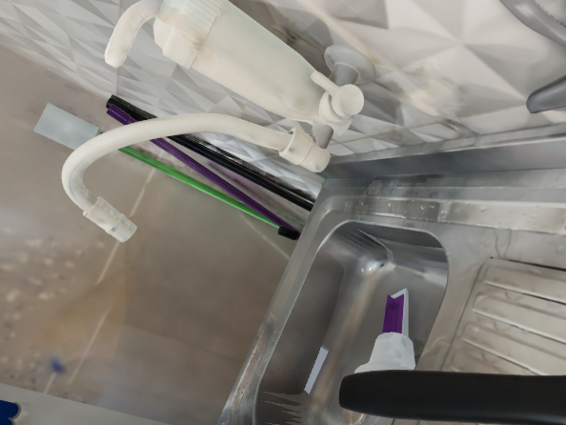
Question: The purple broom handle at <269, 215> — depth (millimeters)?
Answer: 1117 millimeters.

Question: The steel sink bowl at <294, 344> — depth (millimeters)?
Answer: 772 millimeters.

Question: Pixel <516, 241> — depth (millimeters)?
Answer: 407 millimeters.

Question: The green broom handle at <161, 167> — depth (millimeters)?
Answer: 1101 millimeters.

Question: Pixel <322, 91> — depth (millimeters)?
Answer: 385 millimeters.

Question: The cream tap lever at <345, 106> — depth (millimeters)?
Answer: 359 millimeters.

